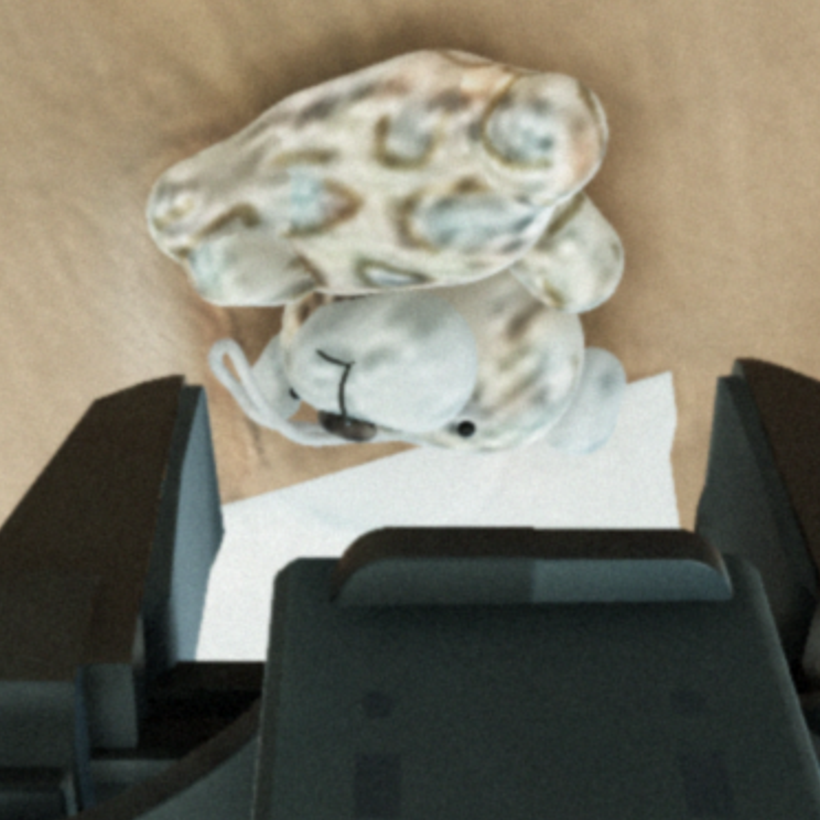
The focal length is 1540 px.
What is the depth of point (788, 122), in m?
0.22
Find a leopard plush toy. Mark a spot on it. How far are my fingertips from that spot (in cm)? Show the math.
Where the fingertips would meet: pixel (447, 445), depth ≈ 16.2 cm
Leopard plush toy: pixel (479, 278), depth ≈ 20.5 cm
Ahead = object depth - fingertip depth = 20.5 - 16.2 = 4.3 cm
Right of the fingertips ≈ 0.7 cm
Down from the fingertips ≈ -1.9 cm
Straight-line distance = sqrt(ahead^2 + right^2 + down^2) = sqrt(4.3^2 + 0.7^2 + (-1.9)^2) = 4.8 cm
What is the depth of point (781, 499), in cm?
13.4
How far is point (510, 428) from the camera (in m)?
0.21
